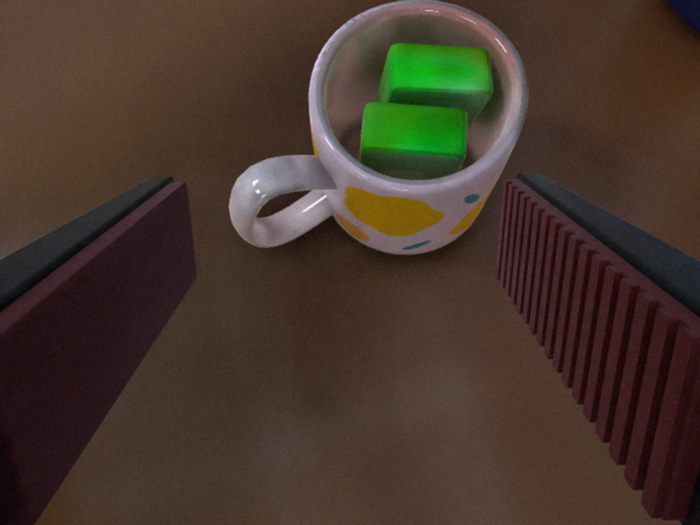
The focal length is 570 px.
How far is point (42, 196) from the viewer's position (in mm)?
349

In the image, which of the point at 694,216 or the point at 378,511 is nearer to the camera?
the point at 378,511

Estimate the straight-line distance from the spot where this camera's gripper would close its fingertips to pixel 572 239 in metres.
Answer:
0.06

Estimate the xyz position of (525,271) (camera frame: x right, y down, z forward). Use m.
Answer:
(0.031, 0.002, 0.103)

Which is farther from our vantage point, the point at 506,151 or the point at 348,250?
the point at 348,250

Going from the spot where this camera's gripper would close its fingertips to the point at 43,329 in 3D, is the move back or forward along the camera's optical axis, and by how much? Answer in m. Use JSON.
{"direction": "back", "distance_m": 0.063}

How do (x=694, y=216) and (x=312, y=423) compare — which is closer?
(x=312, y=423)

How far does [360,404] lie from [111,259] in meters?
0.25

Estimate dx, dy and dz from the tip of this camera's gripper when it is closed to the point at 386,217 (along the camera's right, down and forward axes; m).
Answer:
(0.018, -0.013, 0.144)

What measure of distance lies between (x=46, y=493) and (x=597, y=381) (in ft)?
0.22

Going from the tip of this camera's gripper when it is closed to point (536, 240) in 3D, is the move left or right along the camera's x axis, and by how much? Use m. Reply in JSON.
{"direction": "right", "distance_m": 0.032}

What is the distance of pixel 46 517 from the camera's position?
0.996 ft

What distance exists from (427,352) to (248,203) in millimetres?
134

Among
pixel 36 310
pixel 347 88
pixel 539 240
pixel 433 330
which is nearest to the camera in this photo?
pixel 36 310

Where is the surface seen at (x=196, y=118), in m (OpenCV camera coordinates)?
(-0.096, -0.090, 0.360)

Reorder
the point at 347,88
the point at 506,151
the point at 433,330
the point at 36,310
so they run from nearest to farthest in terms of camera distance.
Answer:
the point at 36,310, the point at 506,151, the point at 347,88, the point at 433,330

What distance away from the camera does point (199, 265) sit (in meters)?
0.34

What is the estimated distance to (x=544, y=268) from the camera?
94 millimetres

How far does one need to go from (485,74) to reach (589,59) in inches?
5.83

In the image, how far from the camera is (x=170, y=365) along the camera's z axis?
32.2cm

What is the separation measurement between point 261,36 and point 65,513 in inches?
11.94

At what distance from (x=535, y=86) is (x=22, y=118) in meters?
0.32

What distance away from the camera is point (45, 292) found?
6.4cm

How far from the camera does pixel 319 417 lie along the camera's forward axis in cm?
31.3

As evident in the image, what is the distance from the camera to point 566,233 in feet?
0.27

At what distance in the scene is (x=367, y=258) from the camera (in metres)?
0.34

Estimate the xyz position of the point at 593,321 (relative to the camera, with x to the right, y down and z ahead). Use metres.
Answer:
(0.032, 0.008, 0.074)
